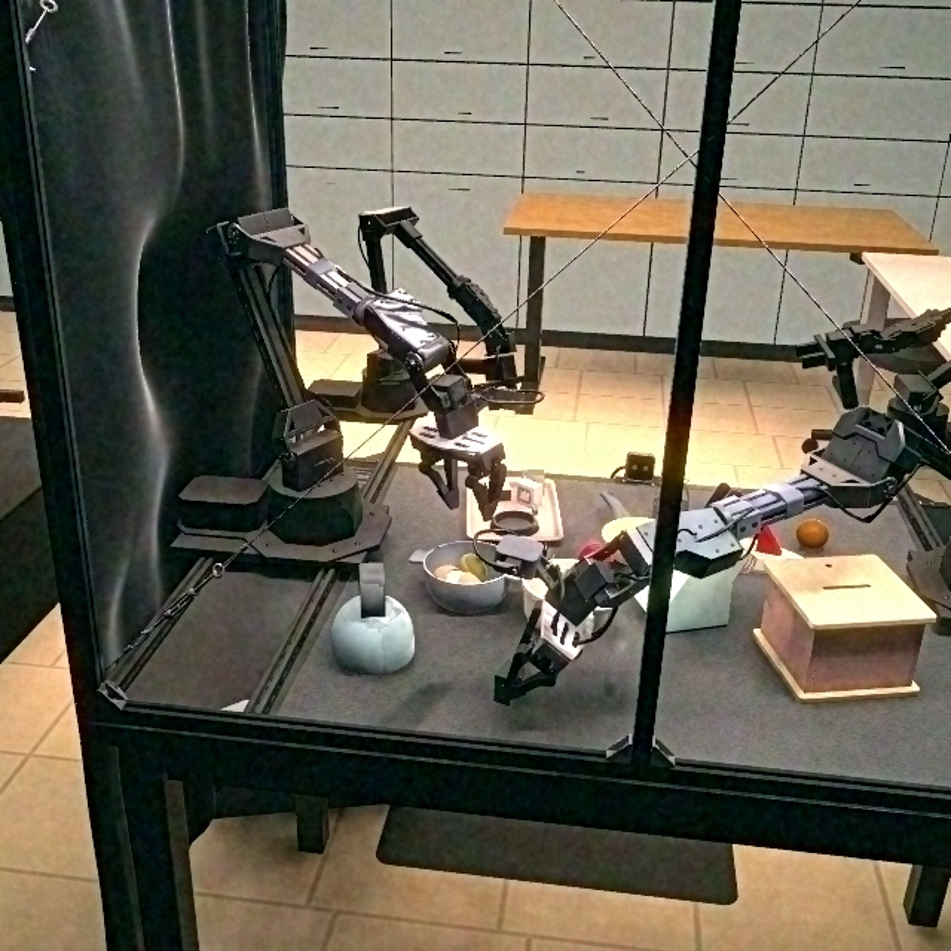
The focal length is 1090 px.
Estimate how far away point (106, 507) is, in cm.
120.2
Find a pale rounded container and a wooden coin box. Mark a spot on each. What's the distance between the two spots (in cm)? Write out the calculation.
Pale rounded container: at (373, 617), depth ≈ 127.3 cm
Wooden coin box: at (818, 642), depth ≈ 123.0 cm
Gap across the image ≈ 50.7 cm
Depth gap = 127.3 - 123.0 = 4.3 cm
Straight-line distance = sqrt(gap across the image^2 + depth gap^2) = sqrt(50.7^2 + 4.3^2) = 50.9 cm
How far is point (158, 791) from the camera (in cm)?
123.6
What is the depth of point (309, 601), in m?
1.411
